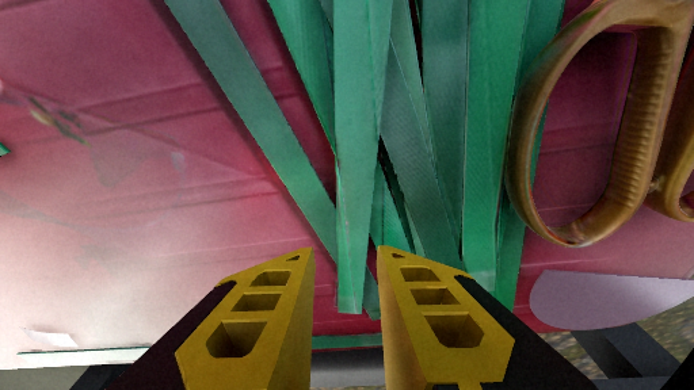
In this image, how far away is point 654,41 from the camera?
63 millimetres

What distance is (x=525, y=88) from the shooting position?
70mm

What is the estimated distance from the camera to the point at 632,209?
0.088m

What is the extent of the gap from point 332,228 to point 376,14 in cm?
8.5

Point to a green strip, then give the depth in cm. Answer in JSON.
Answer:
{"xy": [357, 95], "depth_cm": 7.3}

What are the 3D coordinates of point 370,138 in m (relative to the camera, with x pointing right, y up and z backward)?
(0.009, 0.021, -0.080)

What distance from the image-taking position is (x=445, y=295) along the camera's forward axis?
6.3cm

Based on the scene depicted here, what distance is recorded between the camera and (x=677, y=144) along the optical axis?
0.078 meters

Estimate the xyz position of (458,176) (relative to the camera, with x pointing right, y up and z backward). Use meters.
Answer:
(0.045, 0.007, -0.089)

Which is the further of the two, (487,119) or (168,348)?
(487,119)

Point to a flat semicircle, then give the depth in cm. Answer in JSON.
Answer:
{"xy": [621, 306], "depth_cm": 13.9}

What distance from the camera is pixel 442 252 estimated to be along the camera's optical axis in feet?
0.350

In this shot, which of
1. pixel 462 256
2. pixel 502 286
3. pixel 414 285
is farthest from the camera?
pixel 502 286

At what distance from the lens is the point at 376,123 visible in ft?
0.252

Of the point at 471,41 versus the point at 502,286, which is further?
the point at 502,286

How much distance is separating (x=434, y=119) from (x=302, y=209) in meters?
0.068

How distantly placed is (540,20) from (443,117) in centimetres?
3.7

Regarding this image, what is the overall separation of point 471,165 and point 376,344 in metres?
0.153

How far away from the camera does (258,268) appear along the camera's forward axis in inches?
2.93

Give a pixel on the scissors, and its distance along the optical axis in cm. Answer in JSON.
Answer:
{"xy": [664, 90], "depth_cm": 6.7}
